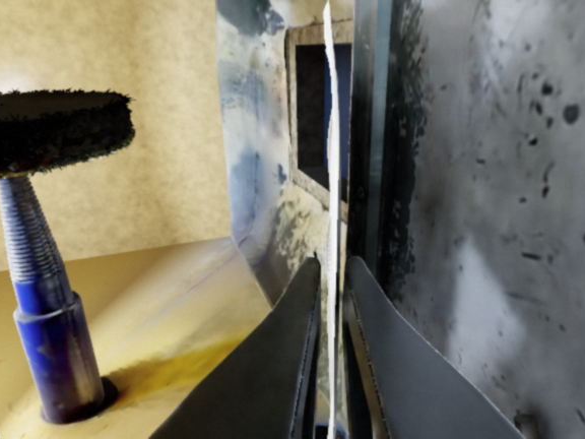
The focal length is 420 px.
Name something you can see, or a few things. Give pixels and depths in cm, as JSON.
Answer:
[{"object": "blue tapered cylinder", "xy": [51, 333], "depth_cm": 23.8}]

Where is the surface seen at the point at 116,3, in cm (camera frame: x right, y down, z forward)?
(-16.2, -20.0, 39.7)

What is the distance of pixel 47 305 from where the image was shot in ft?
0.773

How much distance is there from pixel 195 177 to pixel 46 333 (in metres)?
0.265

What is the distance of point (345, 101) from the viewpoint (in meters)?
0.352

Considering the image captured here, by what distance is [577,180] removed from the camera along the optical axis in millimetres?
91

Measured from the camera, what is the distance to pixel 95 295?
397 millimetres

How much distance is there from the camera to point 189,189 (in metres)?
0.479

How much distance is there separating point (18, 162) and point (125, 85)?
0.921ft

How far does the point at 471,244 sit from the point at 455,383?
7.6 centimetres

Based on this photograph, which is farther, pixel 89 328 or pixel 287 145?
pixel 287 145

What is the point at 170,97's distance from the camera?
17.30 inches

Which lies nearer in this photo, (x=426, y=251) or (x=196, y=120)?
(x=426, y=251)

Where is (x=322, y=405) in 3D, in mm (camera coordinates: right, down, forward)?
(19, 118, 263)

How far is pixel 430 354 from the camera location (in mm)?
69

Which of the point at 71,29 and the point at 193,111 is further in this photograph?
the point at 193,111

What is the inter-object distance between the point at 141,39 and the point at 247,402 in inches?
16.94

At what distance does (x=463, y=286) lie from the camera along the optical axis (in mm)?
134
